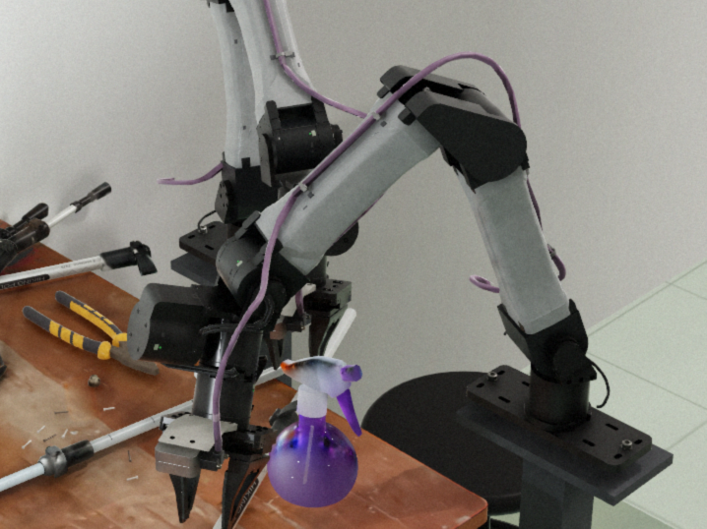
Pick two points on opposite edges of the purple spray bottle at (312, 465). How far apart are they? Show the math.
Physical size ≈ 9.2 cm
Edge pixels: (279, 432), (344, 497)
Apparent size = √((344 - 279)² + (497 - 432)²) = 92 px
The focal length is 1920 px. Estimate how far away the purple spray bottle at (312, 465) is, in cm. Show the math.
Depth = focal length × physical size / apparent size = 1920 × 9.2 / 92 = 192.0 cm
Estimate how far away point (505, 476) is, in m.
2.55
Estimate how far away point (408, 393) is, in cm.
272.2
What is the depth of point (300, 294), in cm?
200.8
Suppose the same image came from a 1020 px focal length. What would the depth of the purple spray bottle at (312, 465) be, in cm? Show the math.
Depth = focal length × physical size / apparent size = 1020 × 9.2 / 92 = 102.0 cm
